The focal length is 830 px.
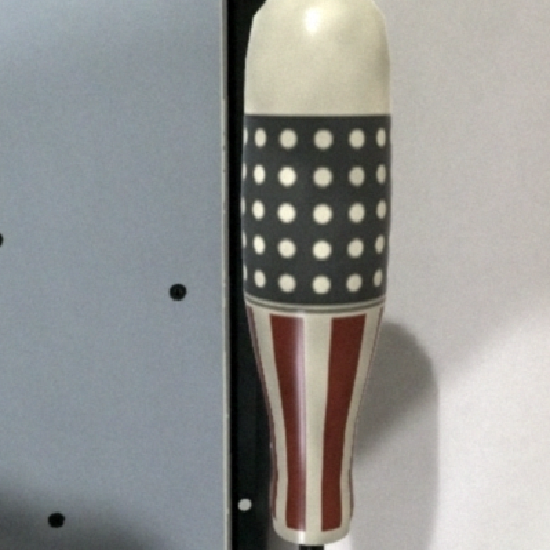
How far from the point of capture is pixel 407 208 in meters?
0.266

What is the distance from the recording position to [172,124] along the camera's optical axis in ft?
0.714

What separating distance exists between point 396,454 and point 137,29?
6.43 inches

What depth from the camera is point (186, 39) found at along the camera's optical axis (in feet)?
0.701

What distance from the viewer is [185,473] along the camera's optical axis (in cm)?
24.1

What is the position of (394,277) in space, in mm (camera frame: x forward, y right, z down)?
(270, 39, 1)

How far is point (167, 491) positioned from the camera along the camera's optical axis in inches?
9.47

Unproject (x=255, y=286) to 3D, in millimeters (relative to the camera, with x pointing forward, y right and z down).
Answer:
(160, -4, 2)

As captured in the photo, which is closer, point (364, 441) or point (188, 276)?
point (188, 276)

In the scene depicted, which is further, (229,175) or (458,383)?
(458,383)

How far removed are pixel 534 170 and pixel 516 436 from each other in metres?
0.095

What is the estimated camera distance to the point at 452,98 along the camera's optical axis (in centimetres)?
26.1

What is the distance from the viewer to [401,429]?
284mm

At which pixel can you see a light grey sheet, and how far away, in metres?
(226, 295), 0.233 metres

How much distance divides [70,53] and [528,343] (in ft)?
0.585

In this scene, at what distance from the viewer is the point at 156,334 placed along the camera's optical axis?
22.9cm

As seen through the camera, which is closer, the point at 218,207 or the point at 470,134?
the point at 218,207

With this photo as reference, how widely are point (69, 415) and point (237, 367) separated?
0.050 metres
